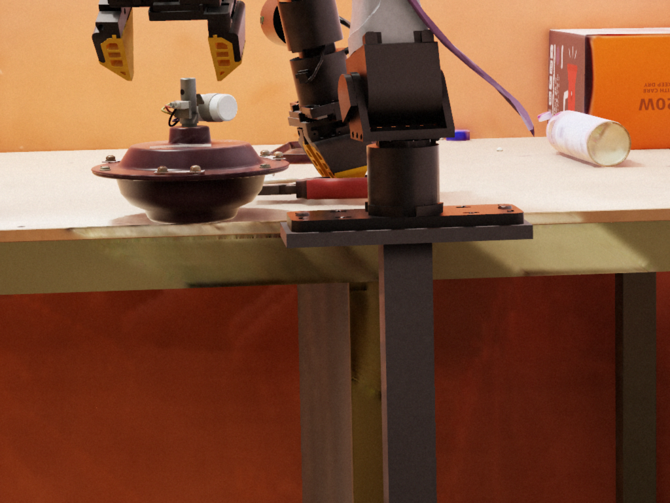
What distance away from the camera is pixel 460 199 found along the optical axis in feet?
6.927

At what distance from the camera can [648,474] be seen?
2.807 metres

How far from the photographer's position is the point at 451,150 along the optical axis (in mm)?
2629

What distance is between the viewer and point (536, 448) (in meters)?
2.864

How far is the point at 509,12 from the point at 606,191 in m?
0.679

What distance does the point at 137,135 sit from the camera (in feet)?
9.055

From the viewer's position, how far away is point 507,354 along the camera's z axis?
284.3 cm

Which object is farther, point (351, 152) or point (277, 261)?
point (351, 152)

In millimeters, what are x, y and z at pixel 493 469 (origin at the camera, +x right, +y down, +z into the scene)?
(211, 290, 2862)

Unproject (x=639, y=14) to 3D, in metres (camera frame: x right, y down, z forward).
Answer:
(0.397, -0.308, 2.798)

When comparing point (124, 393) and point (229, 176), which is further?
point (124, 393)

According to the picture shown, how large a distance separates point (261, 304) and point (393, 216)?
3.280 feet

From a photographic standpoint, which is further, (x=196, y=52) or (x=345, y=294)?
(x=196, y=52)

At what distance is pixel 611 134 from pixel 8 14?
81.3 cm

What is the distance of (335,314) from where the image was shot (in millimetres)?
2214

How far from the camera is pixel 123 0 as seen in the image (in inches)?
73.02

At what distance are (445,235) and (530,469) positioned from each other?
1.105 m
